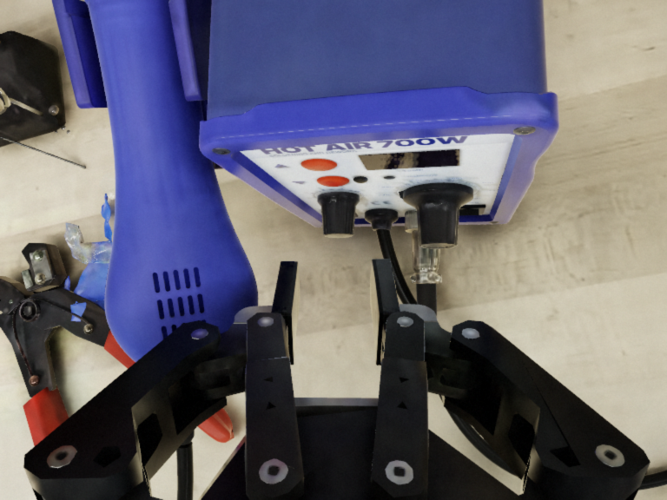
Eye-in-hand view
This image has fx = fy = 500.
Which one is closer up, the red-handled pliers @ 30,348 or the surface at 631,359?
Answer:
The surface at 631,359
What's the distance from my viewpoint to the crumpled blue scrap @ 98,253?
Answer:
Approximately 28.9 cm
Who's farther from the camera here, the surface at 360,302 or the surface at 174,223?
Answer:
The surface at 360,302
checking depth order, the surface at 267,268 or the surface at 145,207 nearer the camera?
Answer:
The surface at 145,207
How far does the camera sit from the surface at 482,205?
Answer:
Approximately 21.7 cm
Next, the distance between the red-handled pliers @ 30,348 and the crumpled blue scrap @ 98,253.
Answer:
Approximately 7.0 cm
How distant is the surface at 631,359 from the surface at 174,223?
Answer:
Approximately 20.9 cm
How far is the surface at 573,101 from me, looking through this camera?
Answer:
Approximately 25.1 cm
